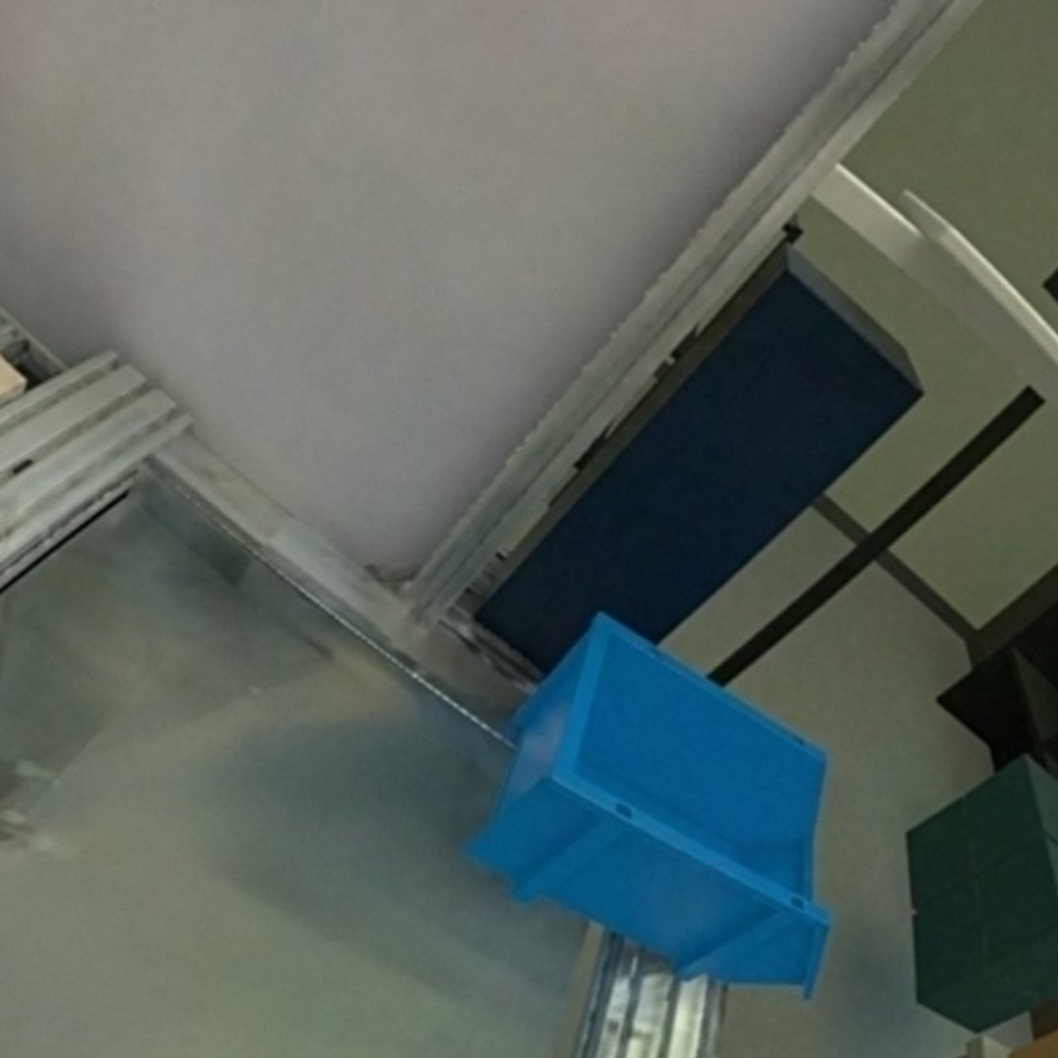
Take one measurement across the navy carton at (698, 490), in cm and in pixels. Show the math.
True size ≈ 12.6 cm
Edge pixels: (623, 424), (763, 548)
Apparent size = √((763 − 623)² + (548 − 424)²) = 187 px
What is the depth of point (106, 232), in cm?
52.5
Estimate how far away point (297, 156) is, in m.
0.47
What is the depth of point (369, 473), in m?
0.56
